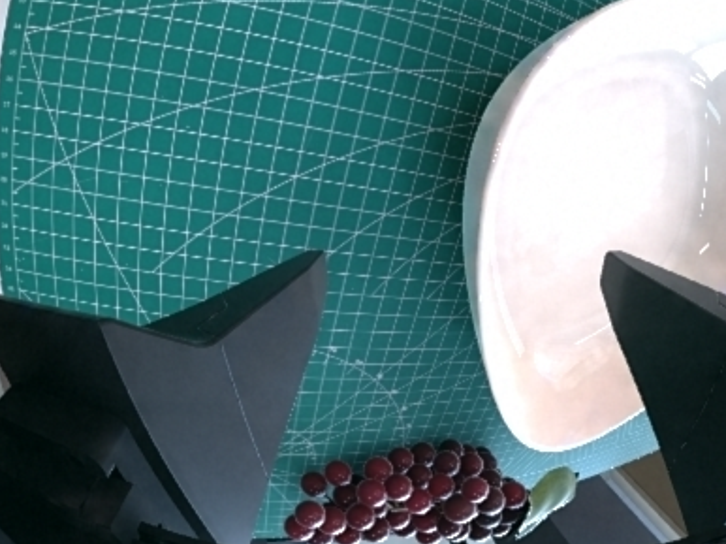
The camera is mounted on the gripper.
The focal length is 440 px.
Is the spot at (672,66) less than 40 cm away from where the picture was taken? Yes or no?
yes
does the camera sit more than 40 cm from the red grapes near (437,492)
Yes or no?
no
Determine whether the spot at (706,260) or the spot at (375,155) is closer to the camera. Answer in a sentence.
That's the spot at (375,155).
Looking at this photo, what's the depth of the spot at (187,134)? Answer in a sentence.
It's 15.2 cm away.
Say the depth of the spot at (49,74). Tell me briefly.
12.6 cm or so.
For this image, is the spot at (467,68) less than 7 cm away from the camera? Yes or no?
no
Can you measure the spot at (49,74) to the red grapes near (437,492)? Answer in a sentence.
I'd say 27.6 cm.
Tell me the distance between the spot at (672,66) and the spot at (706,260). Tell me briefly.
approx 14.4 cm
